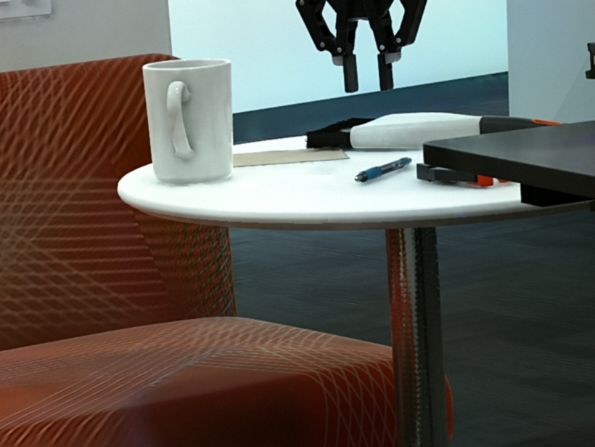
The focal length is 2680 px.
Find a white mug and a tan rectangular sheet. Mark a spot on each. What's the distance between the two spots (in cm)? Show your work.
White mug: at (178, 91), depth ≈ 270.9 cm
Tan rectangular sheet: at (266, 156), depth ≈ 293.1 cm
Gap across the image ≈ 10.6 cm
Depth gap = 293.1 - 270.9 = 22.2 cm
Distance = √(gap across the image² + depth gap²) = √(10.6² + 22.2²) = 24.6 cm
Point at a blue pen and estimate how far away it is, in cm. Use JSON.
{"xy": [370, 173], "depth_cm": 270.2}
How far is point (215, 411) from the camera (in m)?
3.032
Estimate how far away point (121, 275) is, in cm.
354.7
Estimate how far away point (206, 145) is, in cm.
275.8
